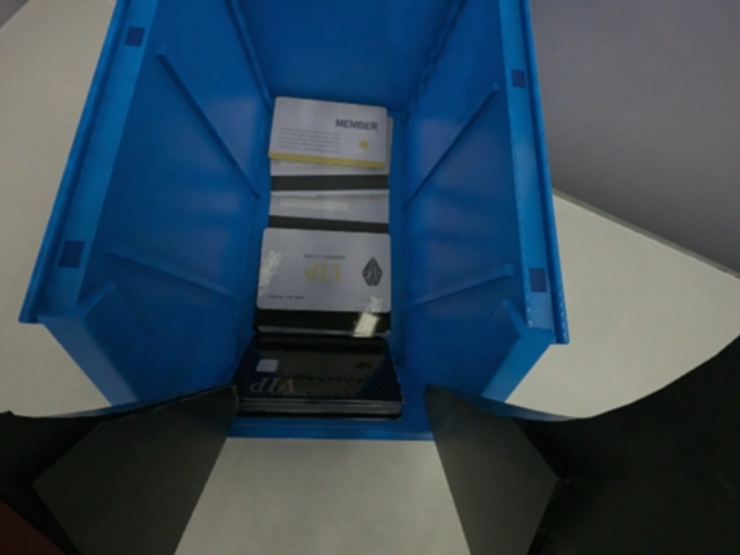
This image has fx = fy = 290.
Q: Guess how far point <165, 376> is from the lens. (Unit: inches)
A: 4.4 in.
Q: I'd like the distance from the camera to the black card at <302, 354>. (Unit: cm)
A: 16.4 cm.
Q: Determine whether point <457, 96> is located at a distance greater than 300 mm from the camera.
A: Nope.
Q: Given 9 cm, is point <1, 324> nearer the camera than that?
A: Nope.
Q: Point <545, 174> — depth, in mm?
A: 102 mm.
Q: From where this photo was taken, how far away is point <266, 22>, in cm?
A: 17.1 cm.
